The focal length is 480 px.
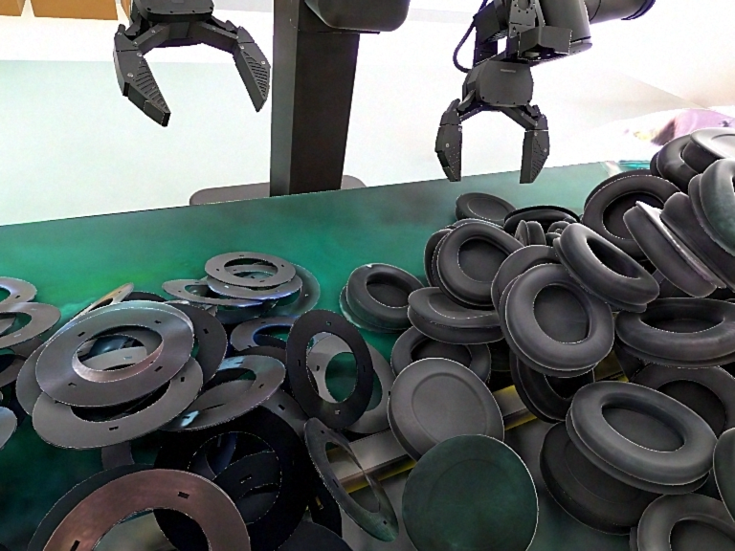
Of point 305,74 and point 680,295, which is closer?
point 680,295

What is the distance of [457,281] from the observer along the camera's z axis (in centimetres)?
45.0

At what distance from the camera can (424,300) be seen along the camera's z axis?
1.501 ft

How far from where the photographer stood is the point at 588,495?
0.363m

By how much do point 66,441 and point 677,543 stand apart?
0.405 m

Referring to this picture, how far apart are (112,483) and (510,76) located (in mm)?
633

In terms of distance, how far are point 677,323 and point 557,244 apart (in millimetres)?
117

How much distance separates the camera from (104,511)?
240mm

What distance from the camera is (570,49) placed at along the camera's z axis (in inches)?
26.59

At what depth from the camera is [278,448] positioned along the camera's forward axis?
31.8cm

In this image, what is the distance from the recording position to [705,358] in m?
0.344

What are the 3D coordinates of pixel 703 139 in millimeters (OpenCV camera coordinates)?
(293, -119, 420)

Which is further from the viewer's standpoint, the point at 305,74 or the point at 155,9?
the point at 305,74

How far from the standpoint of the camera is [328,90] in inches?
44.03

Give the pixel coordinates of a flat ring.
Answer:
(123, 373)

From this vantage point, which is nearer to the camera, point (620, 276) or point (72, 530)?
point (72, 530)

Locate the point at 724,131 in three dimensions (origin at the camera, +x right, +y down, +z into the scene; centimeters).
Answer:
(32.5, -13.1, 43.8)

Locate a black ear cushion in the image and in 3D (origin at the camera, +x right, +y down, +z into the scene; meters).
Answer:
(577, 252), at (0.169, -0.019, 0.388)

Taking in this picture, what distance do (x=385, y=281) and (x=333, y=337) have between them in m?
0.129
